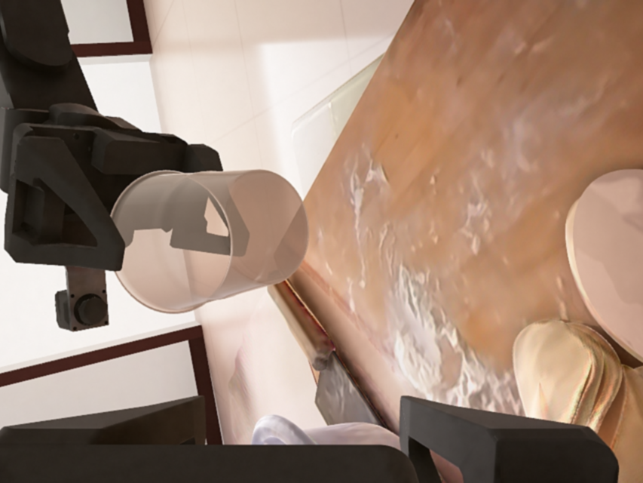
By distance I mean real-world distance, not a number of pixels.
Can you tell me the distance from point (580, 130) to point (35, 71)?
0.343 m

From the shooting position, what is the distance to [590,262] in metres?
0.238

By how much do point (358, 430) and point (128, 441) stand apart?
12.85 inches

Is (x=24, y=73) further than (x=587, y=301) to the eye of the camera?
Yes

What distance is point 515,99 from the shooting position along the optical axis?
26.9cm

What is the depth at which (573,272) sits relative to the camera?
0.831ft

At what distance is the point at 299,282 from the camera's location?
575 millimetres

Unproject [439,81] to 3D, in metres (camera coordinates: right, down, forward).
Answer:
(0.067, -0.091, 0.317)

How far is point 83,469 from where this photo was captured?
0.083m

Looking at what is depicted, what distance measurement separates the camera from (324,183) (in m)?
0.478

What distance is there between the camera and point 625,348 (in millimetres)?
234

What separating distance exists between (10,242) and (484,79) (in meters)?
0.257

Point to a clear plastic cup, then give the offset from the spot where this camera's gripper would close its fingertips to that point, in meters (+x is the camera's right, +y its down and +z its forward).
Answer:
(187,240), offset (-0.050, -0.053, 0.065)

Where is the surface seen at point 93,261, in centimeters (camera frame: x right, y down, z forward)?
(-10.8, 0.9, 26.2)

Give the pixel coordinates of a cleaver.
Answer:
(334,377)

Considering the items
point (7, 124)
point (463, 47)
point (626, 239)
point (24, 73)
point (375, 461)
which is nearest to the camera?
point (375, 461)

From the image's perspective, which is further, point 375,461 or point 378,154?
point 378,154

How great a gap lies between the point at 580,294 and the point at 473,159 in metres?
0.091

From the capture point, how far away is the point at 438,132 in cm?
32.6
